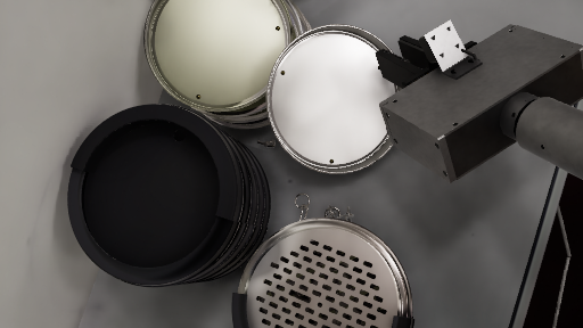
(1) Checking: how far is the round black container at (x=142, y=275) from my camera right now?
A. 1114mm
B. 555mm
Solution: B. 555mm
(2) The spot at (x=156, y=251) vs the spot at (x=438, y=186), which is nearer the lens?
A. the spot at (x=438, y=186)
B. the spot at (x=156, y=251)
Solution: B. the spot at (x=156, y=251)
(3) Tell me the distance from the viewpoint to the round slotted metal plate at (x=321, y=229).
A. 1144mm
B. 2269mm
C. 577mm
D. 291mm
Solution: C. 577mm
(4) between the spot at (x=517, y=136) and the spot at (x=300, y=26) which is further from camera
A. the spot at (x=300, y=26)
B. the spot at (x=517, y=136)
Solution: A. the spot at (x=300, y=26)
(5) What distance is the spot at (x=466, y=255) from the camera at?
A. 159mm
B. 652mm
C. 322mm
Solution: B. 652mm
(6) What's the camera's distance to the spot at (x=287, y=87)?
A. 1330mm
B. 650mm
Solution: B. 650mm
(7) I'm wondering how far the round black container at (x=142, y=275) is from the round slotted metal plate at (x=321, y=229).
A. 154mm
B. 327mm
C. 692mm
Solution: A. 154mm
